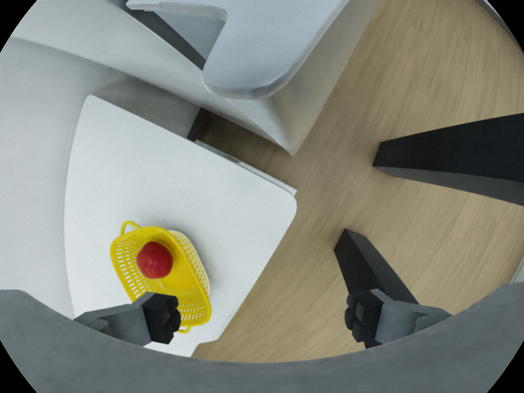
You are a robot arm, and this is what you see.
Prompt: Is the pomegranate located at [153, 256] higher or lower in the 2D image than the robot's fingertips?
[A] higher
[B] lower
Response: A

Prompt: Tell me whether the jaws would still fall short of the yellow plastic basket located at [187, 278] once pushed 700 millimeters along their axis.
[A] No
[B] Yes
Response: A

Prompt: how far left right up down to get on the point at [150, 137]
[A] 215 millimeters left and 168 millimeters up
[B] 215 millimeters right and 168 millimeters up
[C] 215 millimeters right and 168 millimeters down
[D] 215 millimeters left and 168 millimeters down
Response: A

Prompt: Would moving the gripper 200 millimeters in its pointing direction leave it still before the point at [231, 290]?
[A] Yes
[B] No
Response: A

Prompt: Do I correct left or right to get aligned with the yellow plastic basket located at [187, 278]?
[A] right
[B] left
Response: B

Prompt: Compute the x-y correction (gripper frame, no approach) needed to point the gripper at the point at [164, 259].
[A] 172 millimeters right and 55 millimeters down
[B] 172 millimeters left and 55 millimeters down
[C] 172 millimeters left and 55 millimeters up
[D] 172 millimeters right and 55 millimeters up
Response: B

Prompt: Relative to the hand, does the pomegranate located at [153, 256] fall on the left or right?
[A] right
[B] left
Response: B

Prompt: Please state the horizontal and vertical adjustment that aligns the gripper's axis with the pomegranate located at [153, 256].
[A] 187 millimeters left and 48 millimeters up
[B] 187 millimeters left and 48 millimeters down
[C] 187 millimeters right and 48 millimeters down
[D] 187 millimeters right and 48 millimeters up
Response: B

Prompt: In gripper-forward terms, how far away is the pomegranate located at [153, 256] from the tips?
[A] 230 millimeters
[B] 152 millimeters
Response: A

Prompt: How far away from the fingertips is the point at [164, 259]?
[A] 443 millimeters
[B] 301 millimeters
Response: B

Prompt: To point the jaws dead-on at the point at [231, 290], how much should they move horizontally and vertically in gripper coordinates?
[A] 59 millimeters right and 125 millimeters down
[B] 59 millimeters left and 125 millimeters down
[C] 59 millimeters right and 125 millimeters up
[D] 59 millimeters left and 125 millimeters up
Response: B

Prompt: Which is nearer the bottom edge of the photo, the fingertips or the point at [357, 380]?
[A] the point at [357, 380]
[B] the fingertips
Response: A

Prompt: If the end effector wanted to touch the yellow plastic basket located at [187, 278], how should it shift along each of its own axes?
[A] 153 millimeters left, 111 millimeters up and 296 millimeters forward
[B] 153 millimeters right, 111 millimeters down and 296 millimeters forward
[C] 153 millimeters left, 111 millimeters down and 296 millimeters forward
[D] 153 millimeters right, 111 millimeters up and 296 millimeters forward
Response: C

